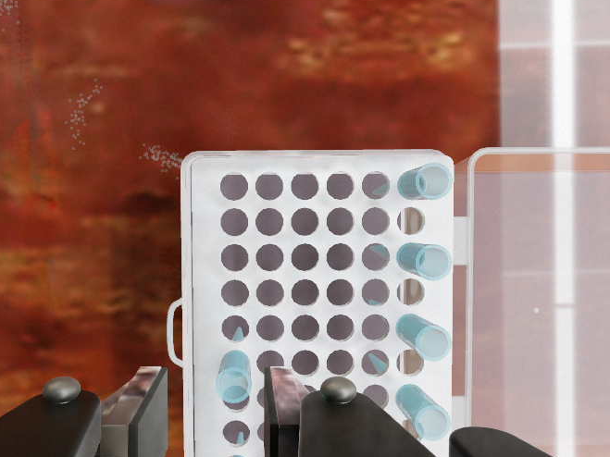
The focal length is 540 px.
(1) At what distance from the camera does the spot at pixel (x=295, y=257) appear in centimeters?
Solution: 21.5
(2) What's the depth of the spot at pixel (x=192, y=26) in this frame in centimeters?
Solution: 21.1
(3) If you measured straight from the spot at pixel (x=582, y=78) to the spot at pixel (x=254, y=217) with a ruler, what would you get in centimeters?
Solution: 15.4
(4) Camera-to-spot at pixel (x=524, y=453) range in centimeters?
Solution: 7.5
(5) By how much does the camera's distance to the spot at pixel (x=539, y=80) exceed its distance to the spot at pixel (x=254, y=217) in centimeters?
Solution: 6.8
